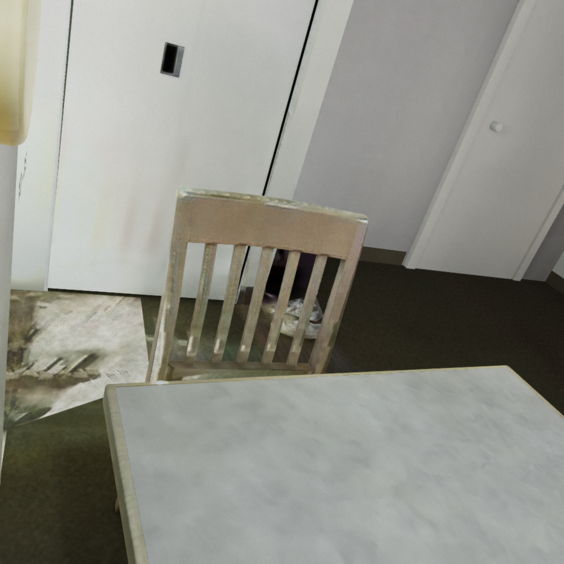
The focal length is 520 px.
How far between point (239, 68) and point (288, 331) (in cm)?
108.3

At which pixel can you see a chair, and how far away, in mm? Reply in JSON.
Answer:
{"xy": [346, 232], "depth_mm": 1119}

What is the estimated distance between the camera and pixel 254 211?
1041 millimetres

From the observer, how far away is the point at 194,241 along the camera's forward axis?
1.003 m

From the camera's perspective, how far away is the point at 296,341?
1.182m

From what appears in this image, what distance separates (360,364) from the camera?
2.270 m

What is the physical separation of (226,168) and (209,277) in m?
1.103

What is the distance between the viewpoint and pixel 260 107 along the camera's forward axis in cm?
197.2

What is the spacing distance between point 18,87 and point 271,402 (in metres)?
0.677

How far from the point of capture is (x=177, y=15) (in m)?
1.722

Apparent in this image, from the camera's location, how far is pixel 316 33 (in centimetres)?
190.0

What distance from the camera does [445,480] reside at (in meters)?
0.681

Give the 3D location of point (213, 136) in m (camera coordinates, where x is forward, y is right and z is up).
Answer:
(1.973, -0.262, 0.556)

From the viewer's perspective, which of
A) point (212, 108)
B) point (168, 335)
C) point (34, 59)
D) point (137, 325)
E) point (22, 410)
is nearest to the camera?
point (34, 59)

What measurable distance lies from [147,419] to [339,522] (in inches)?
9.94

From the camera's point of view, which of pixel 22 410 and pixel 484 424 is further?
pixel 22 410

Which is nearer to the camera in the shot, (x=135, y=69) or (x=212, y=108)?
(x=135, y=69)

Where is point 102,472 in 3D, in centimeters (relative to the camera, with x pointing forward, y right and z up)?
(143.0, -49.6, -52.6)
